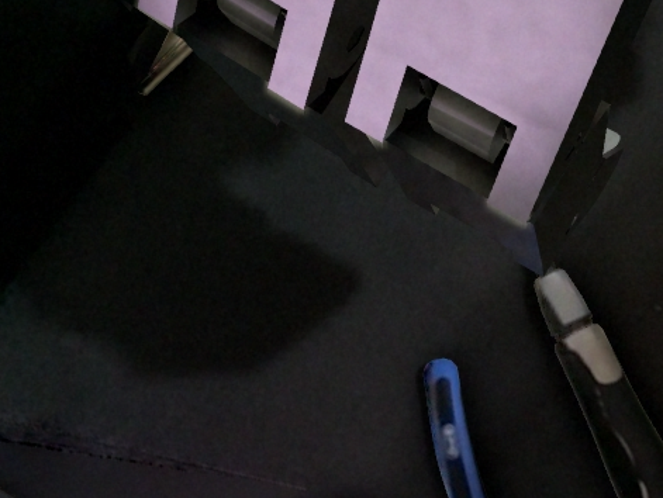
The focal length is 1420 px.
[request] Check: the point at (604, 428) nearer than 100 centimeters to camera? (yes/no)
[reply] yes
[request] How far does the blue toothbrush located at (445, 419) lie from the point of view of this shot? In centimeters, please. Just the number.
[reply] 47.3
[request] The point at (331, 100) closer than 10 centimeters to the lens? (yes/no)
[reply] no
